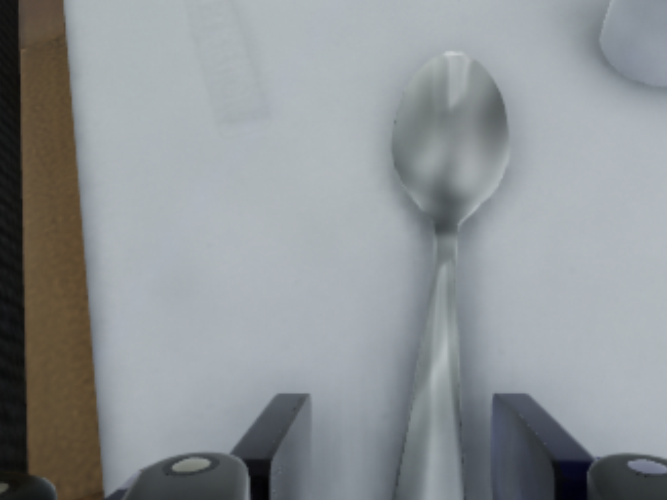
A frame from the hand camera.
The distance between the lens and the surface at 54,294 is 0.193 m.
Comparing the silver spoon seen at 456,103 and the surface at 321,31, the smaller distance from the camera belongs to the silver spoon seen at 456,103.
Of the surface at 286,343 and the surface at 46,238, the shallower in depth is the surface at 286,343.
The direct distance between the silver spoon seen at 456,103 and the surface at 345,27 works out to 0.054 m.
